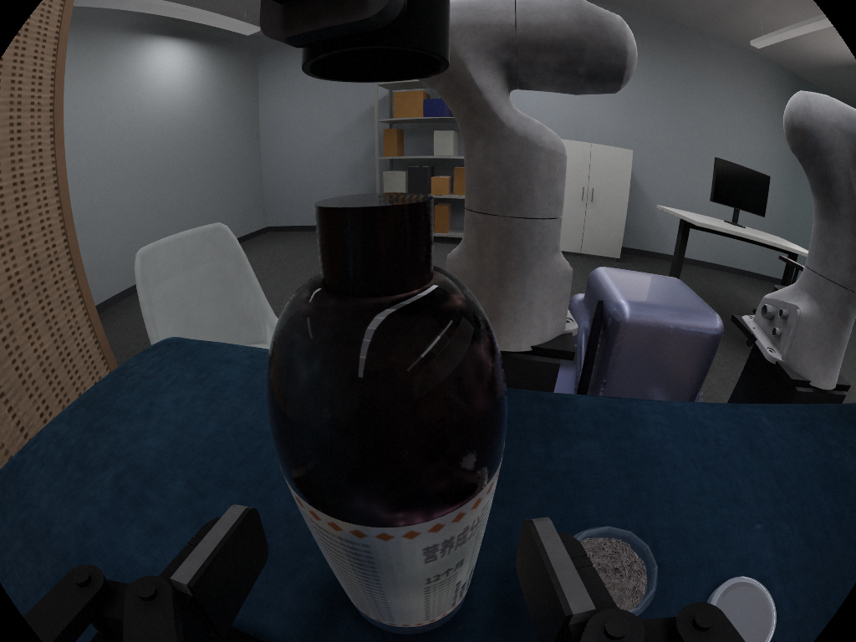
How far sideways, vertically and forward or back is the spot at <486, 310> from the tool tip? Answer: 73 mm to the right, then 46 mm up, then 281 mm forward
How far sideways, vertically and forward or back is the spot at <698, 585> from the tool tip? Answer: 177 mm to the right, then 100 mm down, then 22 mm forward
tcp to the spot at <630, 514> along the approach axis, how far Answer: 85 mm
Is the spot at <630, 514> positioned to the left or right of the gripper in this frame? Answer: Right
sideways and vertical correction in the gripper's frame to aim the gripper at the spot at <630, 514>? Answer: 149 mm to the right, then 76 mm down
